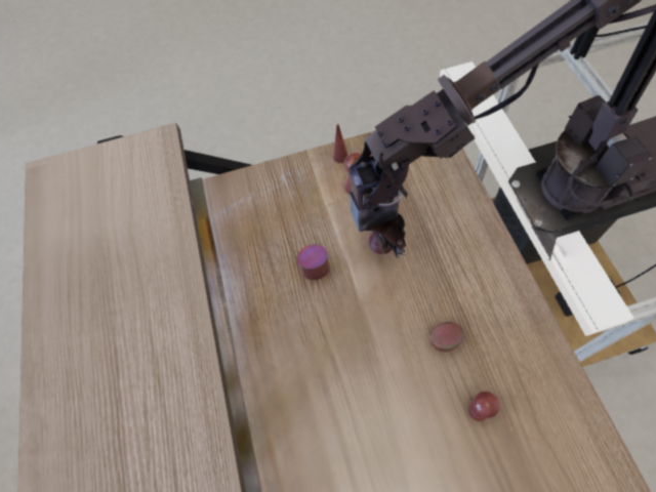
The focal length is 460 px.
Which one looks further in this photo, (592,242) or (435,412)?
(592,242)

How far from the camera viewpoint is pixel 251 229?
68.5cm

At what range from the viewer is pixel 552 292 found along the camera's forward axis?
1154mm

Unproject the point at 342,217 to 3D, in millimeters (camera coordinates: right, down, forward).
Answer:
(22, -42, 679)

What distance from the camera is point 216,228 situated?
69.1 cm

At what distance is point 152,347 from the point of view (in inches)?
19.05

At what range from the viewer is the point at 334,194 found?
699mm

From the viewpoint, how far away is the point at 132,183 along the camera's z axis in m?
0.58

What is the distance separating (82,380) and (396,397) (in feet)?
1.14

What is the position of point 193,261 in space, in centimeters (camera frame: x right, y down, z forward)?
(-15.2, 1.8, 52.5)

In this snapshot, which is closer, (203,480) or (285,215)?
(203,480)

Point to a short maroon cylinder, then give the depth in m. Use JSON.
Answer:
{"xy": [443, 336], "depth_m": 0.568}

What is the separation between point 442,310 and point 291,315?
201mm

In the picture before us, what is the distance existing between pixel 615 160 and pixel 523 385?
11.62 inches

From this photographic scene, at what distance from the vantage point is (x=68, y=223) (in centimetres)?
56.4

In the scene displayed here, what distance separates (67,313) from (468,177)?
0.56 m

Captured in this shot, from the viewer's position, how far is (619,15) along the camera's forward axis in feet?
1.17

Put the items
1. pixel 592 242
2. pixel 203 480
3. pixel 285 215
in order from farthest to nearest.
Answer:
pixel 592 242 > pixel 285 215 > pixel 203 480
